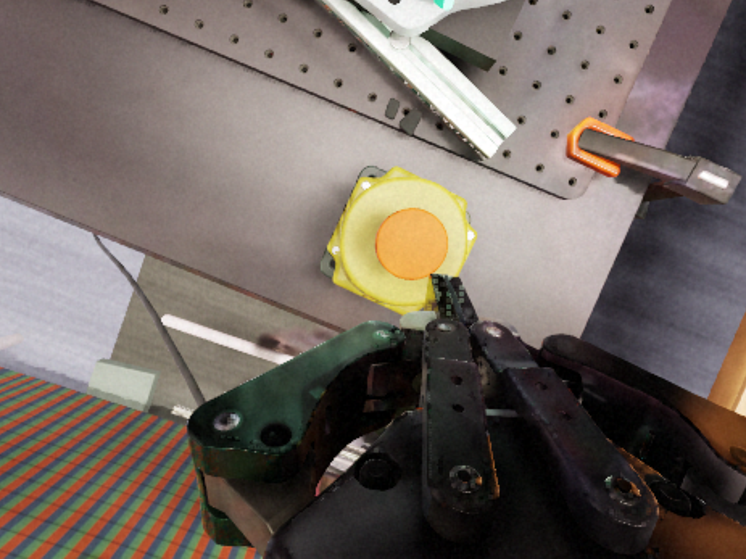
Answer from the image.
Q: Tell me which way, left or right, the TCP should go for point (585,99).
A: Right for point (585,99).
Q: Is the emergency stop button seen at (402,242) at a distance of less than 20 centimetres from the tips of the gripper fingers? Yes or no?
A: Yes.
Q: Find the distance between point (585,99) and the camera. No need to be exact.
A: It's roughly 32 centimetres from the lens.
